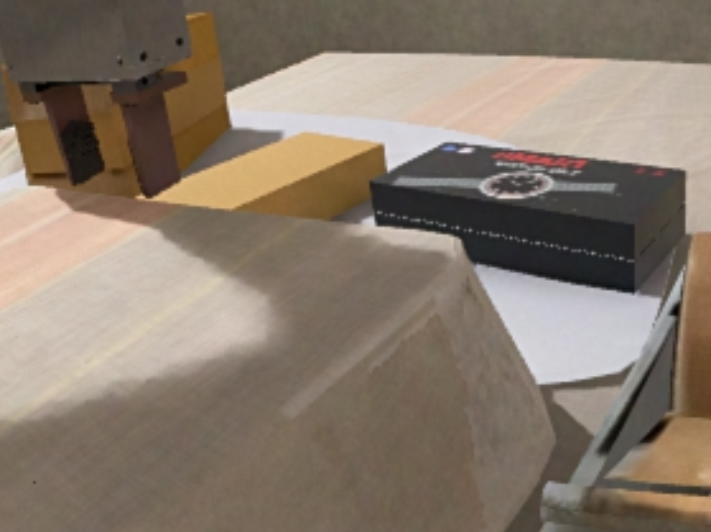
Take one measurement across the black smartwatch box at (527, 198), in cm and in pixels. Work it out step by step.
Real size ≈ 20.0 cm
Opposite edges: (372, 179), (672, 216)
Size in the image = sqrt((672 - 372)^2 + (216 - 179)^2) = 302 px
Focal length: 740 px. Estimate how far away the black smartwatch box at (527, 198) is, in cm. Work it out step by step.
Depth = focal length * real size / size in the image = 740 * 20.0 / 302 = 49.0 cm
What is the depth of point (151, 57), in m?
0.358
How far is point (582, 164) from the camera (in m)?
0.491
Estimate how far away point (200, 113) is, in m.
0.711
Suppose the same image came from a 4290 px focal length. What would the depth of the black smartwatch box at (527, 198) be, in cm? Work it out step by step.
Depth = focal length * real size / size in the image = 4290 * 20.0 / 302 = 284.1 cm
